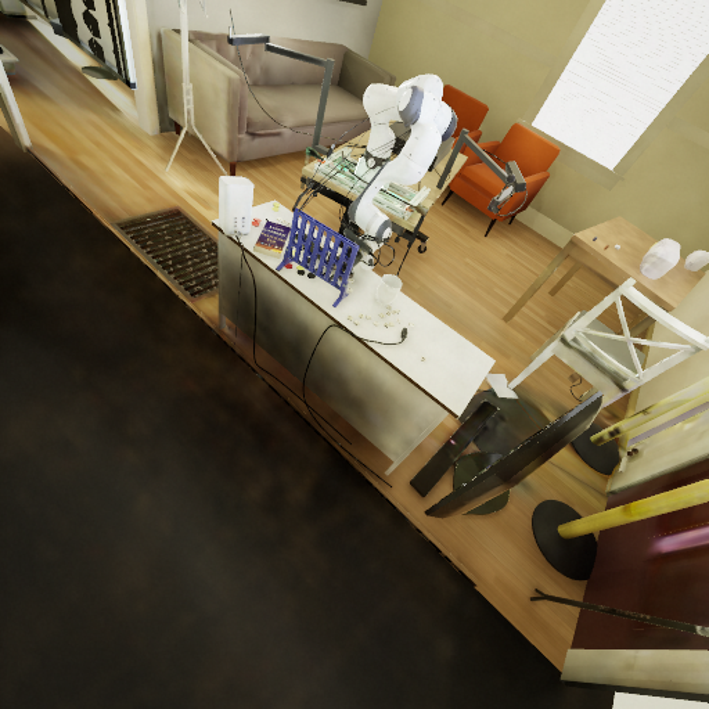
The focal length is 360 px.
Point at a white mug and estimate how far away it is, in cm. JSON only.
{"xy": [389, 283], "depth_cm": 142.3}
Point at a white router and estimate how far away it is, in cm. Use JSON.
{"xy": [231, 189], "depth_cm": 126.5}
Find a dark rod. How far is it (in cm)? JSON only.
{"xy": [686, 626], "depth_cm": 102.7}
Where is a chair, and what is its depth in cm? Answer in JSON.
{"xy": [608, 370], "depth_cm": 185.8}
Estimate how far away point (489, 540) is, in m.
1.61
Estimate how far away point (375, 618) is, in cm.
130.5
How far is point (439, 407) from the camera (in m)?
1.23
